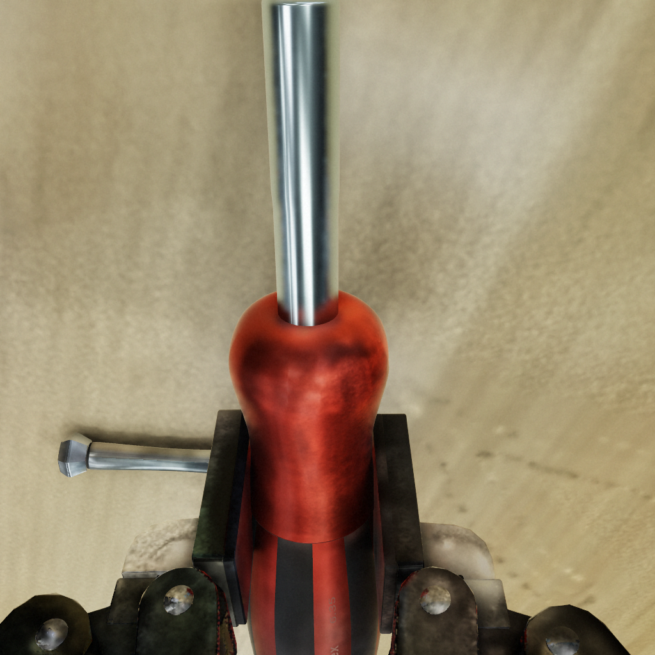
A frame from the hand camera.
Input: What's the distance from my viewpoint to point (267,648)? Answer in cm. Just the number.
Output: 14.5
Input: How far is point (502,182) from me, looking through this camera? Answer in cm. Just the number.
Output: 14.1
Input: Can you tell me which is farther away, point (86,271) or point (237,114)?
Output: point (86,271)
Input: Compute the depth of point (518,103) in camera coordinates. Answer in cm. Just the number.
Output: 13.1
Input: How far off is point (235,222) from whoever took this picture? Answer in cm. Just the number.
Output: 14.6
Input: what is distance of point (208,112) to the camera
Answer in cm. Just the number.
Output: 13.1
